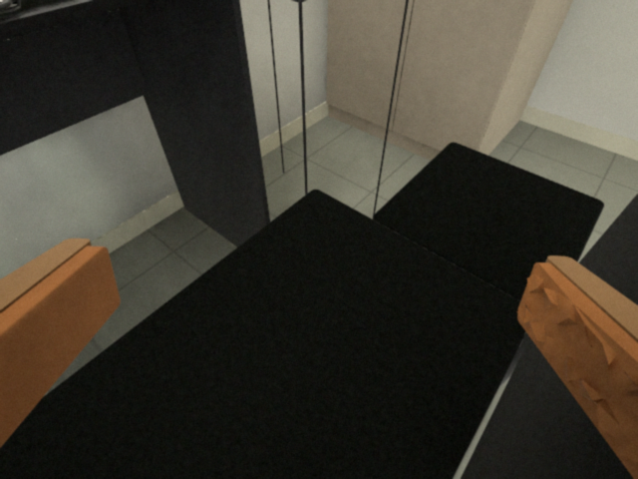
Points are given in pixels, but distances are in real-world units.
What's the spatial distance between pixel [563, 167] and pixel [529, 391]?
About 1476 millimetres.
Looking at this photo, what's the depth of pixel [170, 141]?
Looks like 1047 millimetres.
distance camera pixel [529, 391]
Close to 299 millimetres.
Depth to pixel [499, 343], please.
That's 520 millimetres.
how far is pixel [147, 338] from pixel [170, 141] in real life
I'd say 692 millimetres.
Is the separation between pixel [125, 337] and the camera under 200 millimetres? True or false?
False
